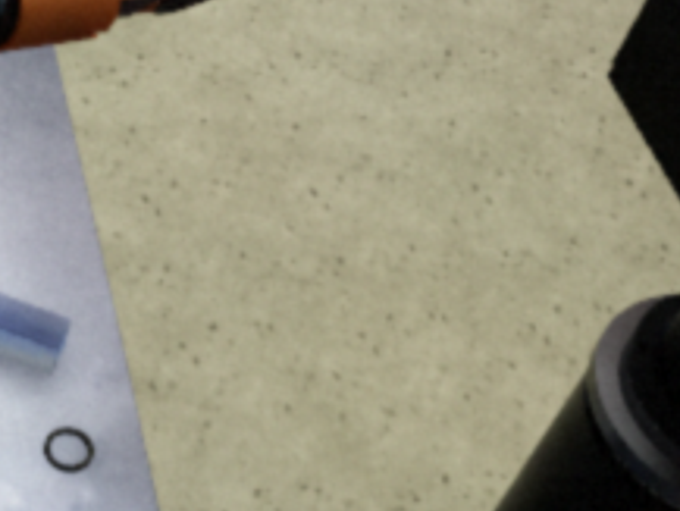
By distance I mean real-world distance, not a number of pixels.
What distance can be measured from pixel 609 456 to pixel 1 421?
42.5 centimetres

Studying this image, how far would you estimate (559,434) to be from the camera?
1189 millimetres

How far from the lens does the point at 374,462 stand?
229.2cm

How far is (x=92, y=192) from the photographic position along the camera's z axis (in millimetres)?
2448

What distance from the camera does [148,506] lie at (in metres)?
1.235

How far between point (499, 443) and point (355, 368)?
0.211 m

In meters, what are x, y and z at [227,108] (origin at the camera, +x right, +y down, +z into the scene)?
(-0.169, -0.222, 2.625)

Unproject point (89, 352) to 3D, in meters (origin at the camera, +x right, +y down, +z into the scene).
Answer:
(-0.188, 0.074, 1.303)

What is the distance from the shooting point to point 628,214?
270.5 cm

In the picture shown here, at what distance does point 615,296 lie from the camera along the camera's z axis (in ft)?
8.504

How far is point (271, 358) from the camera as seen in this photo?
2350mm

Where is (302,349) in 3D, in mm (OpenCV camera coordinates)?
(-52, 127, 2375)

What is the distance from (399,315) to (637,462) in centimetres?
136.2

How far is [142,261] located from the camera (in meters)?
2.394

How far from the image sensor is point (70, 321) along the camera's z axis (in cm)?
127.3
